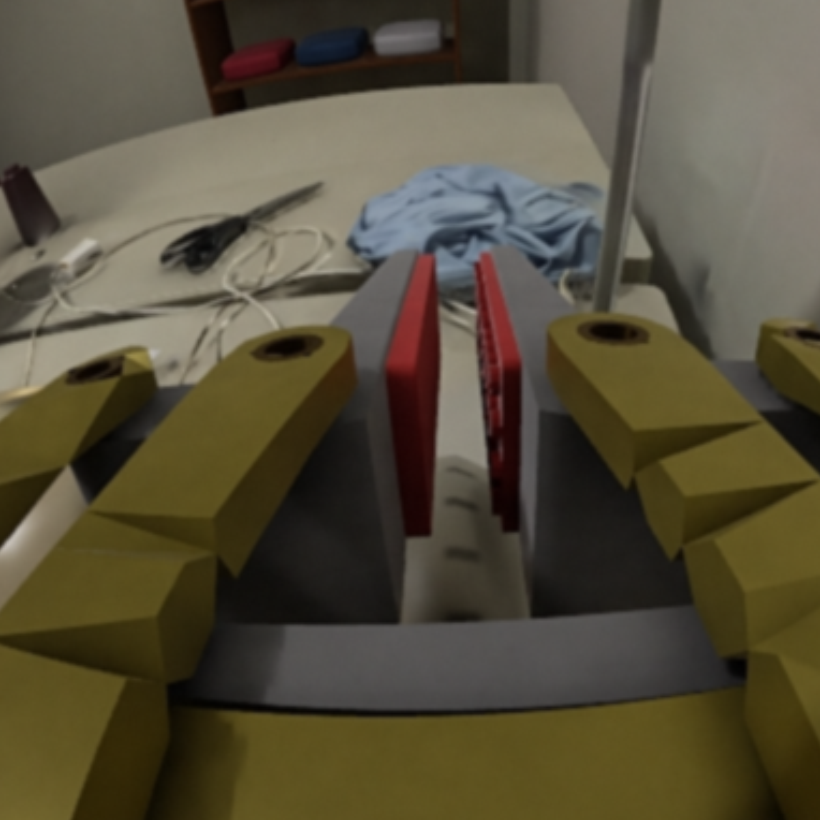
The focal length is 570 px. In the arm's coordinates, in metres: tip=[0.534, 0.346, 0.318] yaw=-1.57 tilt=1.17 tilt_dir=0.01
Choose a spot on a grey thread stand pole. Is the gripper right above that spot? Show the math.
Grey thread stand pole: at (634, 37)
Where the gripper would land: (479, 652)
Gap right in the image ≈ 0.095 m
Gap up in the image ≈ 0.234 m
Image right, in the arm's axes = (cos(yaw), sin(yaw)) = (cos(-1.57), sin(-1.57)) = (0.001, -1.000)
Image up, in the arm's axes = (-sin(yaw), cos(yaw)) = (1.000, 0.001)
Move = gap right × image right + gap up × image up = 0.095 × (0.001, -1.000) + 0.234 × (1.000, 0.001) = (0.234, -0.095) m
Target = tip + move = (0.534, 0.346) + (0.234, -0.095) = (0.768, 0.251) m
Length of the move = √(0.234² + (-0.095)²) = 0.253 m
Lined up (within 0.02 m)? 0.253 ≥ 0.02, so no
